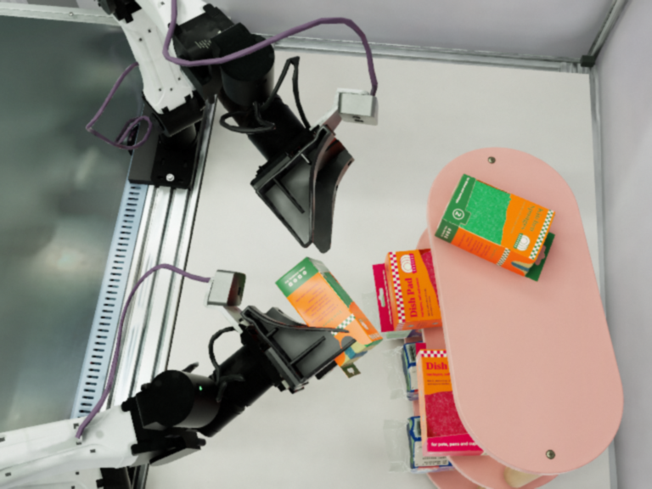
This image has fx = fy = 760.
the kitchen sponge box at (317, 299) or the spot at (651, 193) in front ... The kitchen sponge box at (317, 299).
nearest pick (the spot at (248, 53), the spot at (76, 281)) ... The spot at (248, 53).
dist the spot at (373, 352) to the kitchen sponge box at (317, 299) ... 44.2 centimetres.
